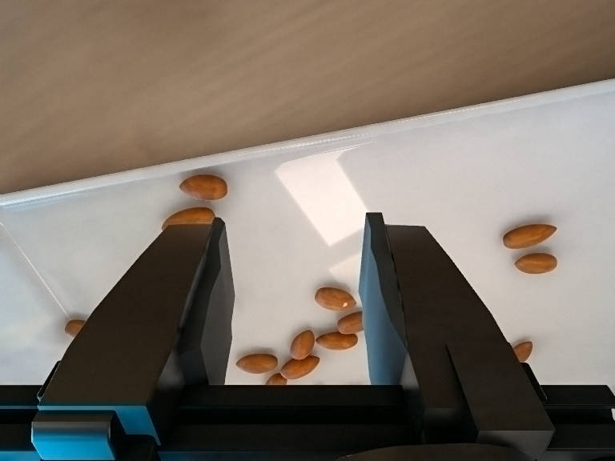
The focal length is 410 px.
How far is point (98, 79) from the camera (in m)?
0.133
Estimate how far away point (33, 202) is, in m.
0.152
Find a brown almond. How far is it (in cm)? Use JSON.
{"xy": [263, 364], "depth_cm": 21.0}
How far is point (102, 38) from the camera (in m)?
0.127
